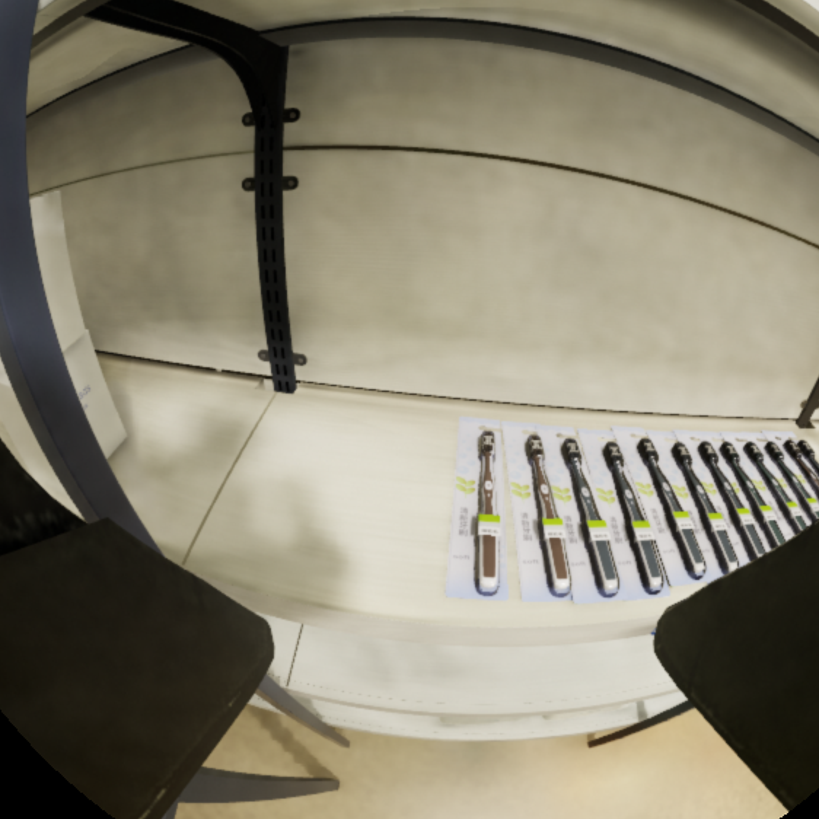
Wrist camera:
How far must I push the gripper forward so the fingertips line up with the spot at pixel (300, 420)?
37.2 cm
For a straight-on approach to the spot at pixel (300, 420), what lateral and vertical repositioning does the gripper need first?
left: 17.6 cm; up: 0.6 cm
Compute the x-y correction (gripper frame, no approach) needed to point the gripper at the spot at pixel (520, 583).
right: 5.7 cm; down: 11.4 cm
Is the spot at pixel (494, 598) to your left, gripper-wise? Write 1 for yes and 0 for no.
0
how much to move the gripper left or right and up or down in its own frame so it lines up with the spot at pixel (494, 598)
right: 3.4 cm; down: 12.0 cm
